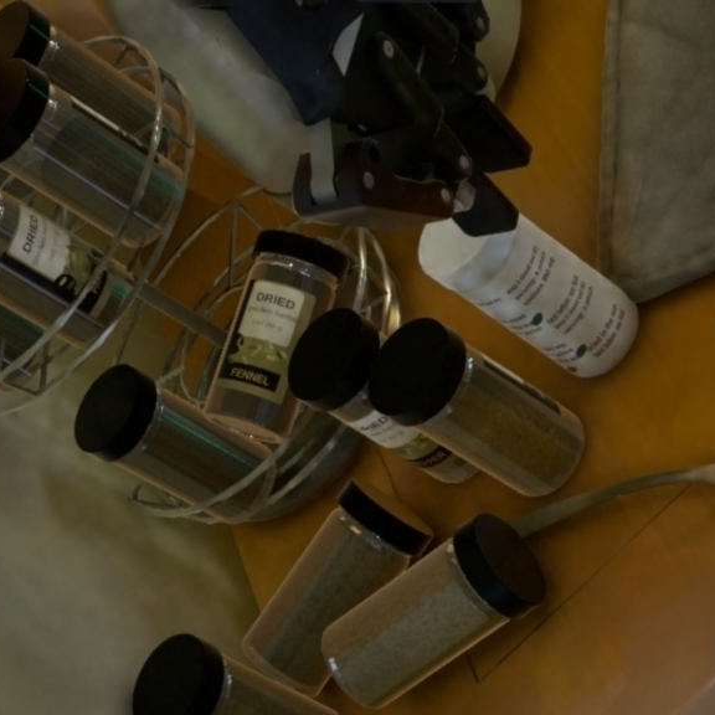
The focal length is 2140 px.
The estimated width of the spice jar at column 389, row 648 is 39 mm.
